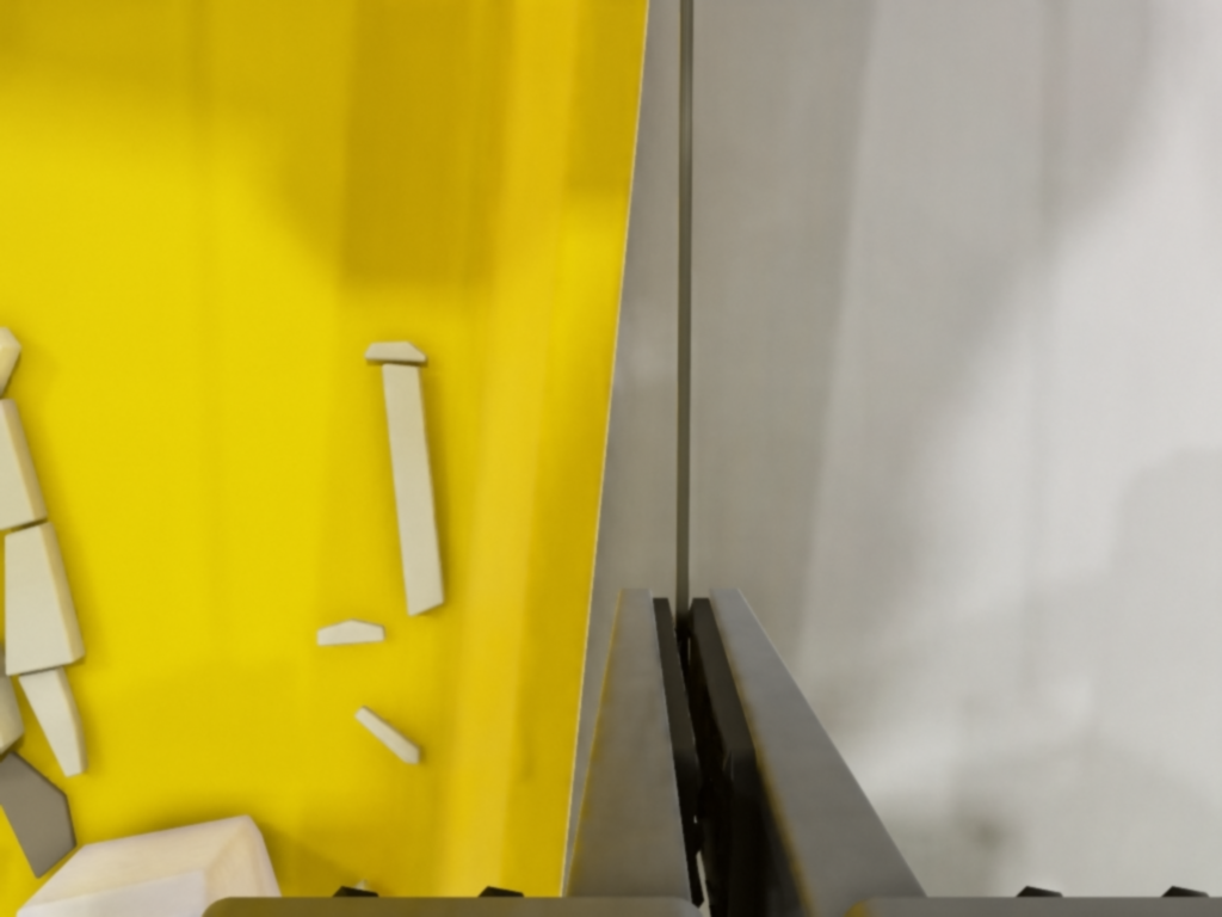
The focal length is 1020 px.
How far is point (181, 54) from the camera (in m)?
0.182
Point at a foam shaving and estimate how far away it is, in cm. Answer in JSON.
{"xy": [392, 737], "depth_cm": 19.2}
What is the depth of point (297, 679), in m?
0.194
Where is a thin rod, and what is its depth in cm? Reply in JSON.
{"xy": [684, 4], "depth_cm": 11.6}
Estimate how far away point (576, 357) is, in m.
0.151
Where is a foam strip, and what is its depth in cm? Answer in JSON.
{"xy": [35, 597], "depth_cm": 18.6}
